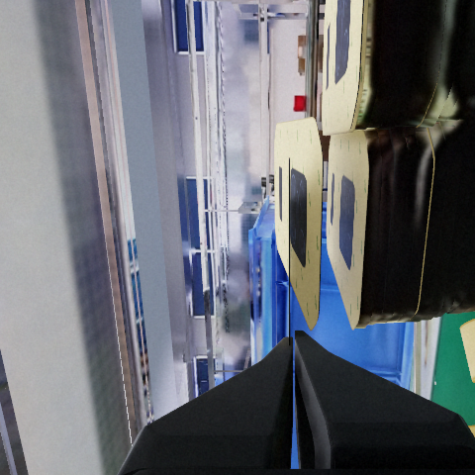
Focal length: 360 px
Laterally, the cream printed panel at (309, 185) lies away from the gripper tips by 0.7 cm right.
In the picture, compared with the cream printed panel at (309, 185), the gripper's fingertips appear lower.
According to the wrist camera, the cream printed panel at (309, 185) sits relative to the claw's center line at 5.1 cm up.
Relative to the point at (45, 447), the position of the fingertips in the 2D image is higher.
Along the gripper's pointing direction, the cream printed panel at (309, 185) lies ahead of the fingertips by 4.1 cm.
